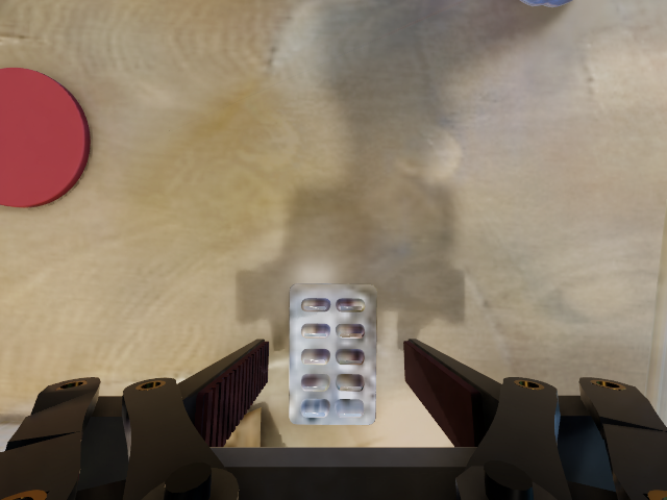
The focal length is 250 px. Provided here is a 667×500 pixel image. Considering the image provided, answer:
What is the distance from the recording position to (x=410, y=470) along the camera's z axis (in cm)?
3.9

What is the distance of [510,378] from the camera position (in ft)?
0.22

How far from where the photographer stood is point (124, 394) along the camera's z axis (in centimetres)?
5.7

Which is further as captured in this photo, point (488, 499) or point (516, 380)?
point (516, 380)

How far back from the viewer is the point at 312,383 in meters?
0.16

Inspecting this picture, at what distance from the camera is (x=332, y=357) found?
0.546ft

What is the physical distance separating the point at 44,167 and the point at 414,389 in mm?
257

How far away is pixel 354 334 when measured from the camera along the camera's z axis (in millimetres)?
156

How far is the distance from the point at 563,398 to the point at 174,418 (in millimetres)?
91

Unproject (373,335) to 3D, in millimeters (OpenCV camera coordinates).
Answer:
(27, 57, 166)

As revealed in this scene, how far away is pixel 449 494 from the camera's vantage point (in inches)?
1.37

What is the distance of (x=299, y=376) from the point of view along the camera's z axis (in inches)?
6.57

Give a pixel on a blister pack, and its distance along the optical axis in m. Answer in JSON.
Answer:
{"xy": [324, 374], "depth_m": 0.166}

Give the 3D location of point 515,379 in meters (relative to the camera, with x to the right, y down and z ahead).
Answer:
(0.047, 0.034, 0.065)

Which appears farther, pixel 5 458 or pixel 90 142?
pixel 90 142

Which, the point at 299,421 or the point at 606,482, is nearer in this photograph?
the point at 606,482

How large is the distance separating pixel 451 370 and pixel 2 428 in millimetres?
275
